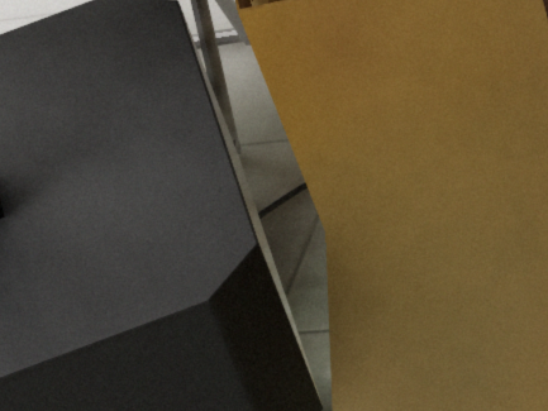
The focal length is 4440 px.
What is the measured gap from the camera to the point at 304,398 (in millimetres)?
4312

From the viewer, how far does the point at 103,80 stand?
454.4cm

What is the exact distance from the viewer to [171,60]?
453.4 cm

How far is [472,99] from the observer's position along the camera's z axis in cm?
421.4

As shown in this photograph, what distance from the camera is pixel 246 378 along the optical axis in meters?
4.234

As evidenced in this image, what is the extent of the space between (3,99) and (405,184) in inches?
21.00

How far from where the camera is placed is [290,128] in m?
4.260

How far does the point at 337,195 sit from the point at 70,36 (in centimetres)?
49.5

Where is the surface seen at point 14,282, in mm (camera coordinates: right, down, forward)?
(-251, 75, 4298)

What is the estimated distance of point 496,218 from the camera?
4219mm

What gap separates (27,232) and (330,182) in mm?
319

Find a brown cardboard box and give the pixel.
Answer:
[437,294]

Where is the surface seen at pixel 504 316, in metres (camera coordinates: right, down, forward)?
(0.219, 0.106, 4.230)

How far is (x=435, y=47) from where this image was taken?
13.839ft

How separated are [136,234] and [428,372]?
314mm
